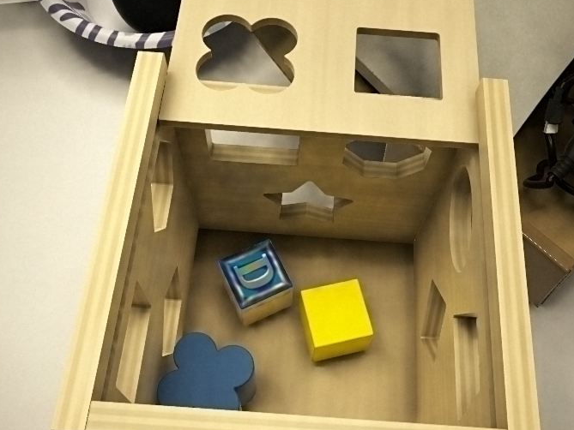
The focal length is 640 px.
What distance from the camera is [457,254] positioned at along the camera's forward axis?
0.27 metres

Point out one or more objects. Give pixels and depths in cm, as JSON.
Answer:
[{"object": "letter block", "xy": [259, 267], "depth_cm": 31.9}, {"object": "black cable", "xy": [553, 116], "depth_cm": 36.3}, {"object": "yellow cube", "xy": [334, 313], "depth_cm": 31.1}]

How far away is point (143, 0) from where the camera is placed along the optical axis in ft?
1.27

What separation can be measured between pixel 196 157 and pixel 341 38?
0.08 meters

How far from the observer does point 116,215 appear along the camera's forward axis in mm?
213

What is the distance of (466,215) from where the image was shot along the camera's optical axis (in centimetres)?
27.9

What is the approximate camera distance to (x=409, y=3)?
0.897ft

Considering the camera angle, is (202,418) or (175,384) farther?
(175,384)

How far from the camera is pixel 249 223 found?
352 millimetres

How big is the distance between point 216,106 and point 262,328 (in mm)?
135

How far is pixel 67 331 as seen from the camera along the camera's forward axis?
1.118 feet

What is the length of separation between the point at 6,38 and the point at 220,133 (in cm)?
16.0

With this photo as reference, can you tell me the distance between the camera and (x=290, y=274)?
13.80 inches

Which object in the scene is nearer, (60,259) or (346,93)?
(346,93)

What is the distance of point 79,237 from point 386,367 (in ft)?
0.60

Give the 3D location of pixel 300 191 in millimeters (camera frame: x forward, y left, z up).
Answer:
(380, -8, 14)

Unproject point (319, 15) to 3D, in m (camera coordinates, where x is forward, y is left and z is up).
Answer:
(0.270, -0.014, 0.083)

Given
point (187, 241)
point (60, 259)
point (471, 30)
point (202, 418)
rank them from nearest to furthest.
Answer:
1. point (202, 418)
2. point (471, 30)
3. point (187, 241)
4. point (60, 259)
